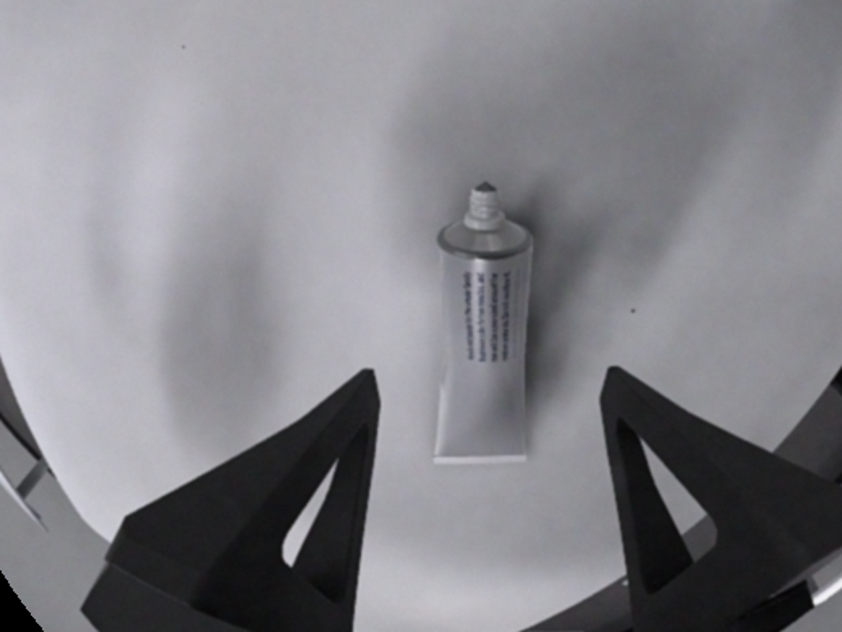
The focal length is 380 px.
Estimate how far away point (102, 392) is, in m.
0.205
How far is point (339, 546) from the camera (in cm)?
7.1
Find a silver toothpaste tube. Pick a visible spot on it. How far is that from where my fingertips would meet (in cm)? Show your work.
Where the fingertips would meet: at (492, 386), depth ≈ 10.4 cm
Silver toothpaste tube: at (486, 397), depth ≈ 15.7 cm
Forward = object depth − fingertip depth = 15.7 − 10.4 = 5.3 cm
Right of the fingertips ≈ 0.0 cm
Down from the fingertips ≈ 2.1 cm
Distance = √(forward² + right² + down²) = √(5.3² + 0.0² + 2.1²) = 5.7 cm
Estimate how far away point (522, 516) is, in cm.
23.3
